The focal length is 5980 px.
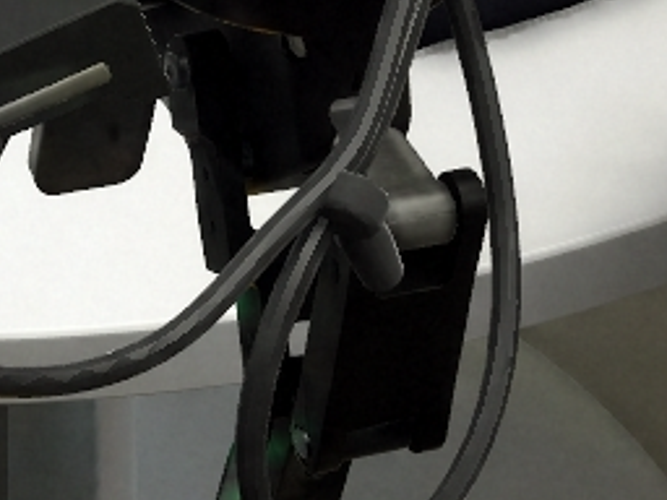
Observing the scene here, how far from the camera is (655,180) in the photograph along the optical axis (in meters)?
1.534

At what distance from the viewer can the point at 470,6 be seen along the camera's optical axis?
3.158 feet

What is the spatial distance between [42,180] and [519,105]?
44.5 cm

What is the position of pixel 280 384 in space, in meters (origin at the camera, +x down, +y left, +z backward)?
(0.023, 0.009, -1.030)

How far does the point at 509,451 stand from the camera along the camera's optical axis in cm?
241.0

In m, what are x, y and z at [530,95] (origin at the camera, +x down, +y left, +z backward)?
(-0.040, -0.051, -1.554)

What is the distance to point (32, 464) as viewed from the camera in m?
2.121

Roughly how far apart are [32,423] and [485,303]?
606mm

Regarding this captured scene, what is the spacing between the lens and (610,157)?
1539 mm

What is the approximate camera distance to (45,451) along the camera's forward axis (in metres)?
2.118

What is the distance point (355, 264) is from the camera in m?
0.891

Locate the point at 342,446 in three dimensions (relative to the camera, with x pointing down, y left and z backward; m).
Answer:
(0.033, -0.002, -1.016)

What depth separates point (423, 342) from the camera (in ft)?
3.308

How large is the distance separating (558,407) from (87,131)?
1325mm

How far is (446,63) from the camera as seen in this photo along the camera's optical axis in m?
1.562
